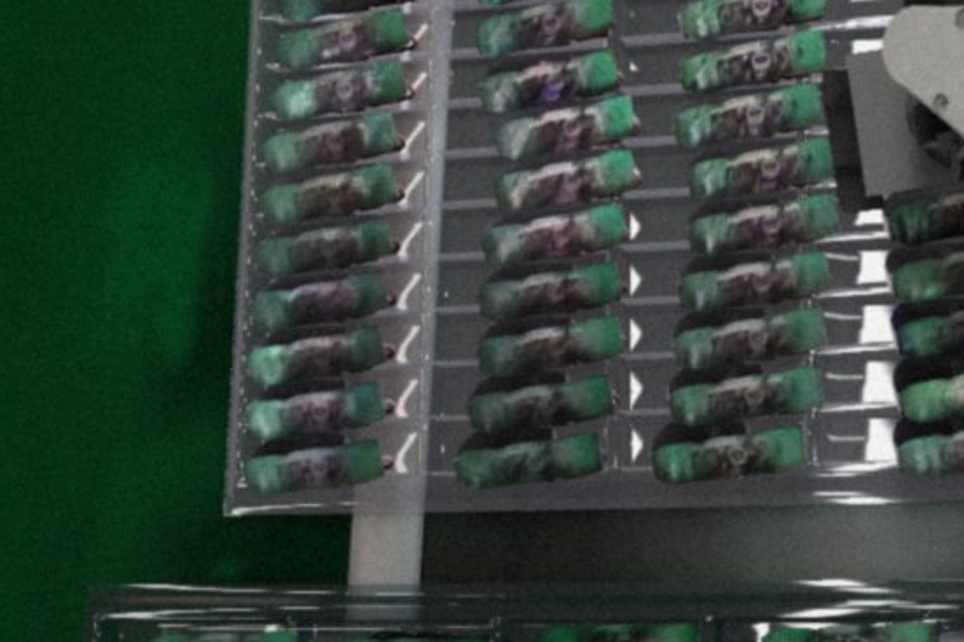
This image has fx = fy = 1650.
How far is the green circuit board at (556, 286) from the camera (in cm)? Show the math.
Real span: about 7.6 cm
Endpoints: (476, 297), (619, 278)
Span in pixels = sqrt((619 - 476)^2 + (297 - 278)^2) = 144 px
Distance from the camera = focal length * real span / span in pixels = 1650 * 7.6 / 144 = 87.1 cm
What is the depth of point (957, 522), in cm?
82.7
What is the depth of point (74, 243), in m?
0.965
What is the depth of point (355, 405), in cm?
84.9
